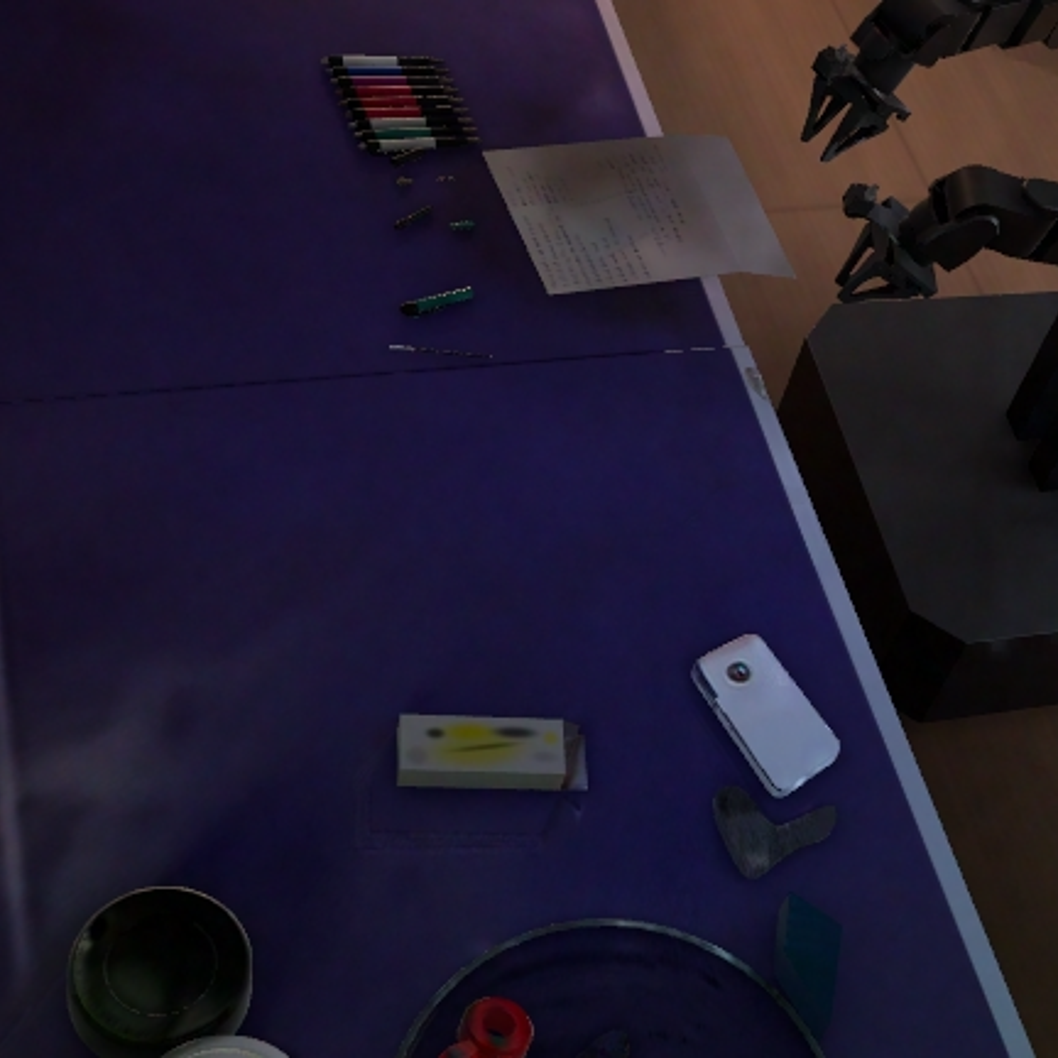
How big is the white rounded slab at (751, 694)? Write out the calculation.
Physical size: about 15.1 cm
Opposite edges: (719, 649), (810, 775)
Size in pixels = sqrt((810 - 719)^2 + (775 - 649)^2) = 155 px
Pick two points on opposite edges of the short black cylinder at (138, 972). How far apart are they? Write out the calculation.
Physical size: about 13.7 cm
Opposite edges: (66, 972), (251, 972)
Size in pixels = 251 - 66 = 185 px
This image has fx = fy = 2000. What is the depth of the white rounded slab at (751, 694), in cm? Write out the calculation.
Depth = focal length * physical size / size in pixels = 2000 * 15.1 / 155 = 194.8 cm
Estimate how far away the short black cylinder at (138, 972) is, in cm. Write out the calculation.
Depth = focal length * physical size / size in pixels = 2000 * 13.7 / 185 = 148.1 cm
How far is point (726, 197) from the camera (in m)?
2.28
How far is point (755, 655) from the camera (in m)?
1.89
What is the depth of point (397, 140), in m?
2.18
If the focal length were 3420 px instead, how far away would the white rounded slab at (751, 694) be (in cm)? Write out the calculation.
Depth = focal length * physical size / size in pixels = 3420 * 15.1 / 155 = 333.2 cm
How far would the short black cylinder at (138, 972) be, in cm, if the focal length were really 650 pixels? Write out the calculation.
Depth = focal length * physical size / size in pixels = 650 * 13.7 / 185 = 48.1 cm
